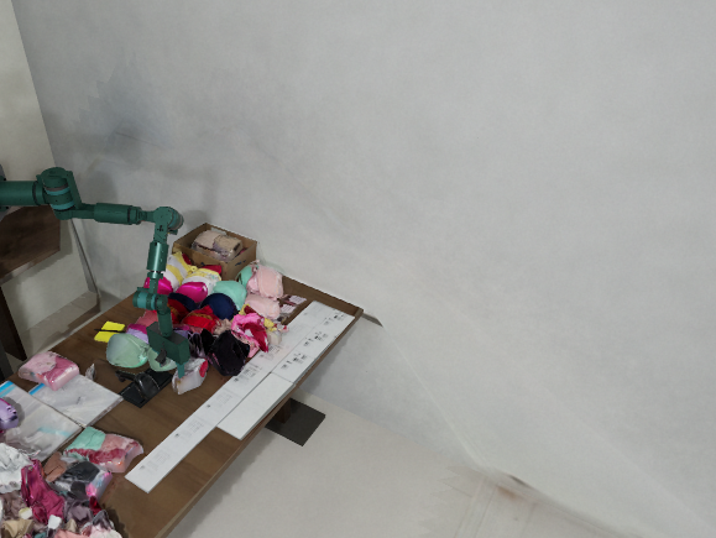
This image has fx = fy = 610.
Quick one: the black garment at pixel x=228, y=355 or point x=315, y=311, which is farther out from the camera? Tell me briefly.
Point x=315, y=311 is more distant.
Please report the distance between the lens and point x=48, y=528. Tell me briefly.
1.61 meters.
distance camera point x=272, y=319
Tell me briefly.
Somewhere near 2.49 meters.
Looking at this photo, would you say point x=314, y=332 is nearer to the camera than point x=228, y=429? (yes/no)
no
